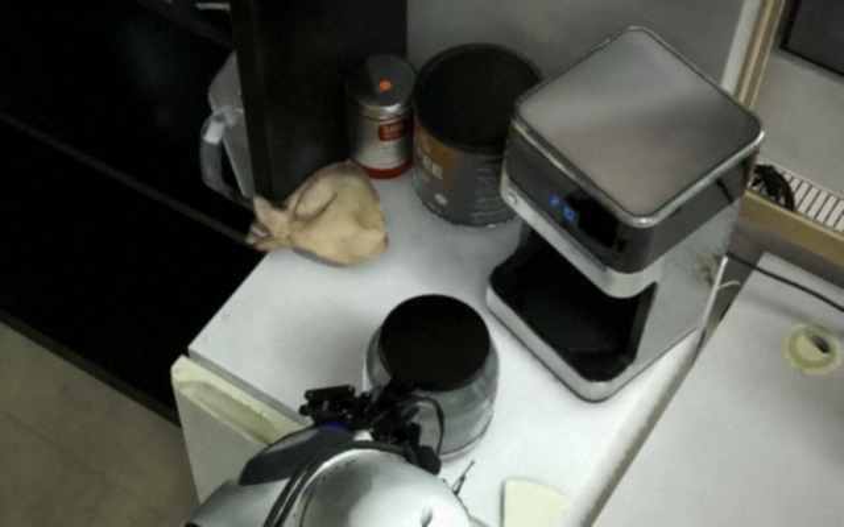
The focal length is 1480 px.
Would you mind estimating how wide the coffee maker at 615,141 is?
27 centimeters

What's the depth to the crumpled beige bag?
181 centimeters

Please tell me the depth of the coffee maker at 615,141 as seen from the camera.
148 centimeters

